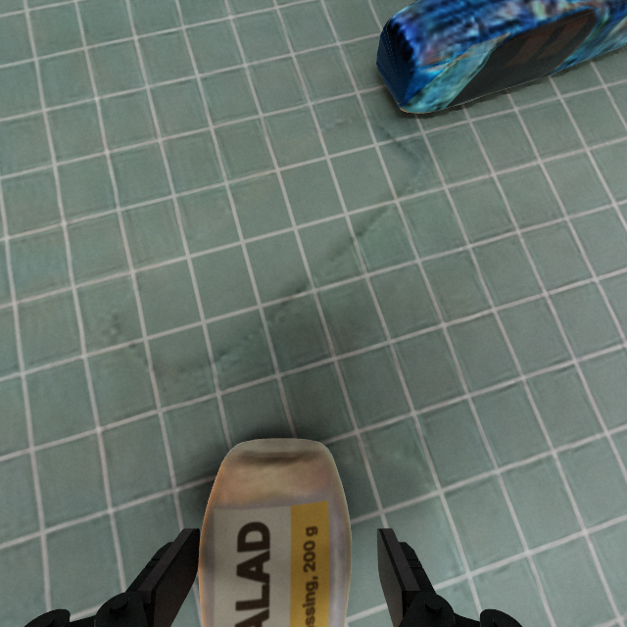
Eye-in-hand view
What's the depth of pixel (x=209, y=391) in this frame, in centimeters?
around 17.2 centimetres
Check the photo: how much farther is pixel (x=95, y=516) than pixel (x=337, y=610), in centimeters?
around 3.5 centimetres
Of the two, pixel (x=258, y=425) and pixel (x=448, y=608), which one is farther back?
pixel (x=258, y=425)
Tell me if pixel (x=447, y=344) is beyond 9 centimetres from the camera. Yes or no?
yes
What's the straight distance from pixel (x=209, y=391) over to pixel (x=447, y=344), in centimeters?
around 15.8 centimetres
